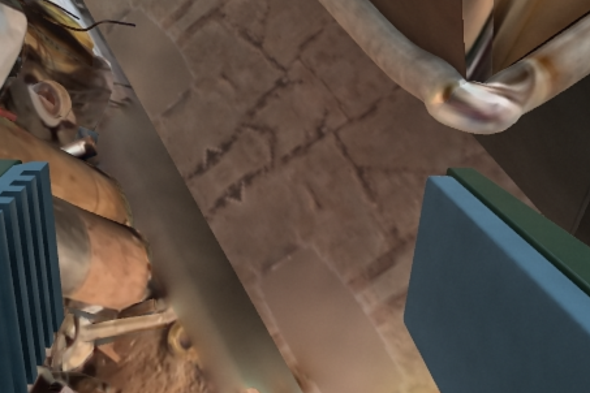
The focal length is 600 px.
Point (x=397, y=8) is located 337mm from the end effector's fingertips.
For the jaws to point directly at point (x=460, y=0), the camera frame direction is up.
Relative to the end effector, point (x=460, y=0) falls on the right.
